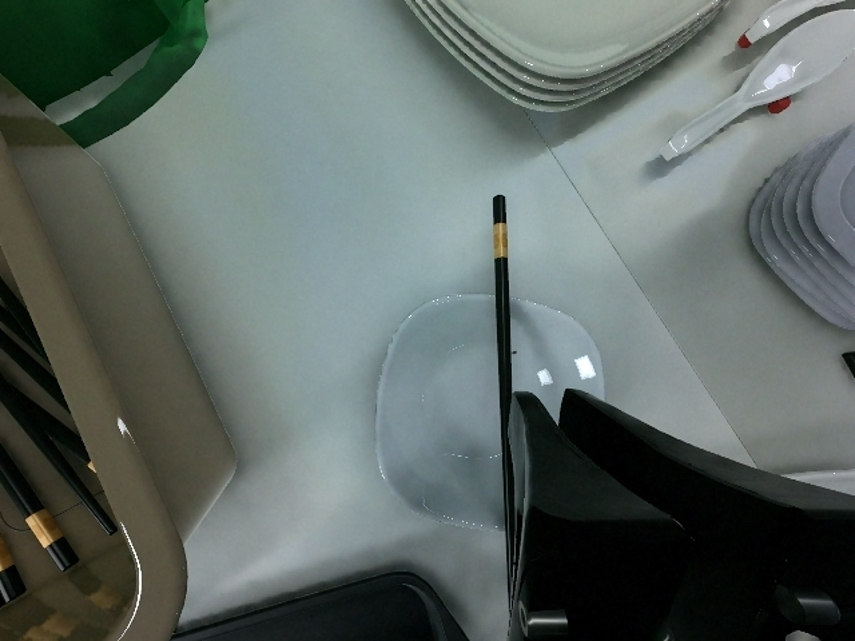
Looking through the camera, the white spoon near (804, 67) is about 8.3in away.
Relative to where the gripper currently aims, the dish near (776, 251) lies 7.3in right and 2.1in up.
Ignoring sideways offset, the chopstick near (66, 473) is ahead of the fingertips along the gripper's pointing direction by 1.4in.
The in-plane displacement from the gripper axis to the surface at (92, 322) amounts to 7.3in left and 1.2in up.
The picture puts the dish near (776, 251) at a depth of 7.7in.
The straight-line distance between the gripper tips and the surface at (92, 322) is 7.5in.
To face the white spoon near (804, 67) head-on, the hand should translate 8.9in right and 6.9in up.
